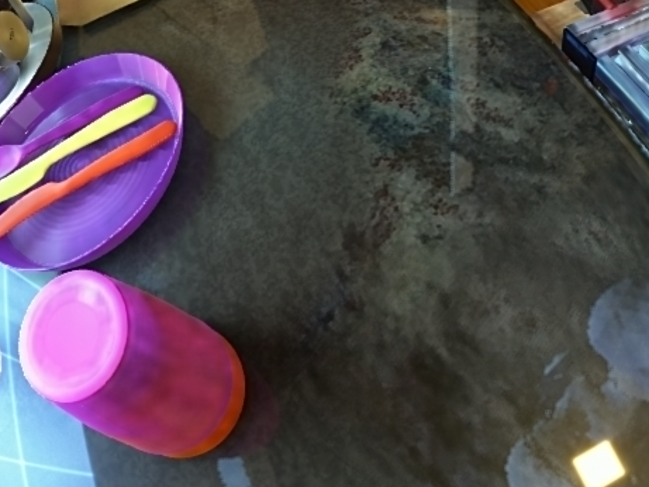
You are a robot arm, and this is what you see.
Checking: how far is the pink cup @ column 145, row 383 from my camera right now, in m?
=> 0.199 metres.
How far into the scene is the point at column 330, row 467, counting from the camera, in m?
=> 0.250 metres.
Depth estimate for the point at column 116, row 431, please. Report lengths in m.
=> 0.209 metres.
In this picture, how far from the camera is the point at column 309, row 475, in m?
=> 0.251 metres.
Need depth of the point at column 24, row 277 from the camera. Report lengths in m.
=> 0.337 metres.
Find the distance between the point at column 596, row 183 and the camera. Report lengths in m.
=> 0.284 metres.
